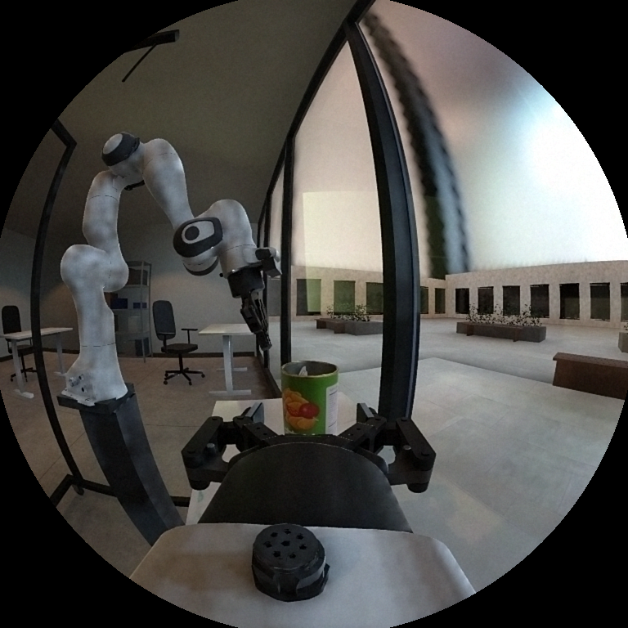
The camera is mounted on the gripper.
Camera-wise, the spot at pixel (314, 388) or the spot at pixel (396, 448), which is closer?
the spot at pixel (396, 448)
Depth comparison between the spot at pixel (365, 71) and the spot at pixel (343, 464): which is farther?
the spot at pixel (365, 71)
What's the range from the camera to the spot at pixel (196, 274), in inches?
about 19.9 inches
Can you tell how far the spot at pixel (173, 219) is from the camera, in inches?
about 18.4 inches
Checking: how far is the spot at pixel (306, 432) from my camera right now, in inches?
about 8.8 inches
